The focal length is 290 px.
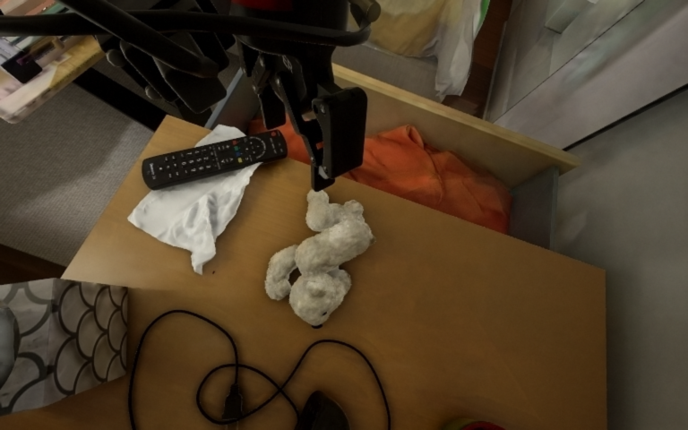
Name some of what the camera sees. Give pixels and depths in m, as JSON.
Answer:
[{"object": "tissue box", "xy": [91, 316], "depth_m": 0.319}, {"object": "crumpled white sheet", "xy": [183, 209], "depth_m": 0.439}, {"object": "white plush toy", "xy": [311, 297], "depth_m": 0.361}, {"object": "black remote", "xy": [258, 151], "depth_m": 0.465}, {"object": "black power cord", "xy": [232, 401], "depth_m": 0.362}]

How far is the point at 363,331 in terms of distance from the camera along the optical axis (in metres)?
0.426

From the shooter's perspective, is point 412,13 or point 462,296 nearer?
point 462,296

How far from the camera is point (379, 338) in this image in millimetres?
427

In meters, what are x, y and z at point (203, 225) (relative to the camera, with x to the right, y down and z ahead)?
(-0.201, 0.015, 0.423)

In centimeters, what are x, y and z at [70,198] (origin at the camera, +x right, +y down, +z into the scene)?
(-103.9, -6.3, 111.8)

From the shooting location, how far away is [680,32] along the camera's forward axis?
0.593m

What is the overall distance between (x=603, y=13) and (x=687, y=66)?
57.8 cm

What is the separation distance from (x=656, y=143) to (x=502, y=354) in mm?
569

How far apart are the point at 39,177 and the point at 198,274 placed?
3.960 feet

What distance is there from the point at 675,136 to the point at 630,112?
92 mm

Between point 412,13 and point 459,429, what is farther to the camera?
point 412,13

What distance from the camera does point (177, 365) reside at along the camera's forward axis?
379 millimetres

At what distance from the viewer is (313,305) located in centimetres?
36.2

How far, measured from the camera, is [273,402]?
0.382 m

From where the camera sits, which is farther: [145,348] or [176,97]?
[145,348]

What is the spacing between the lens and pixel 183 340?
15.28 inches

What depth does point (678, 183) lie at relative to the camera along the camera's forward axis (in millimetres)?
541
